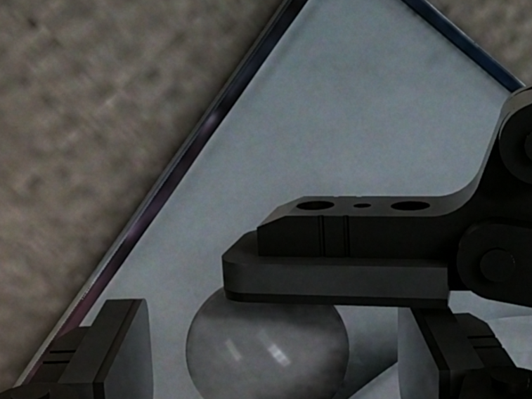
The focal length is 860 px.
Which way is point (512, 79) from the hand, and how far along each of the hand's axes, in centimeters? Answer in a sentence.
That's 6.7 cm to the right, 3.9 cm up and 9.9 cm forward.

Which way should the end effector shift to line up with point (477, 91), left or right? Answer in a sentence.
Pretty sure it's right.

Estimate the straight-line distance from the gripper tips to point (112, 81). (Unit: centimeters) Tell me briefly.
Around 9.4 cm, I'd say.

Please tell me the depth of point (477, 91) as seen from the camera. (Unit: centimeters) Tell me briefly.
Roughly 24.3 cm.

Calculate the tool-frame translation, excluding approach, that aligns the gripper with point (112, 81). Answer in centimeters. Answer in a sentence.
The in-plane displacement from the gripper axis to point (112, 81) amounts to 4.1 cm to the left and 4.1 cm up.

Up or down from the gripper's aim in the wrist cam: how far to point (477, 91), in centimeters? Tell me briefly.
Approximately 3.6 cm up.

